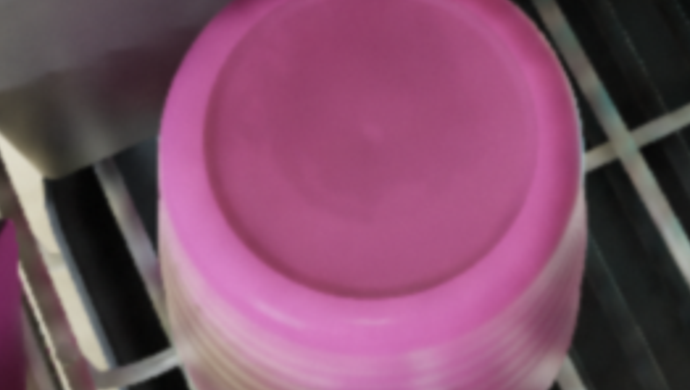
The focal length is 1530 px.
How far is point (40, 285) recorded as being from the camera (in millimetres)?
251

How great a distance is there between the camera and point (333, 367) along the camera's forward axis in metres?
0.205

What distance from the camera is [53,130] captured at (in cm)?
25.6

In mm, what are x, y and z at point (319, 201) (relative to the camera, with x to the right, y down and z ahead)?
(-3, 1, 201)

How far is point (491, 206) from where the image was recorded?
0.200 meters

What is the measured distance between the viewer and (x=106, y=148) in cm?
28.1

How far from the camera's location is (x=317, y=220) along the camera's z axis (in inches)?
7.89

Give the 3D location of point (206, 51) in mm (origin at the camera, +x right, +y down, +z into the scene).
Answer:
(-19, -19, 207)

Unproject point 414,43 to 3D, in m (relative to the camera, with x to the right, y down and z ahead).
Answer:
(0.009, -0.020, 0.207)

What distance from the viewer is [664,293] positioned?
30.2cm

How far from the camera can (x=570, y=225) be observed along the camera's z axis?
204 mm

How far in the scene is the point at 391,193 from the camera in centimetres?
20.1
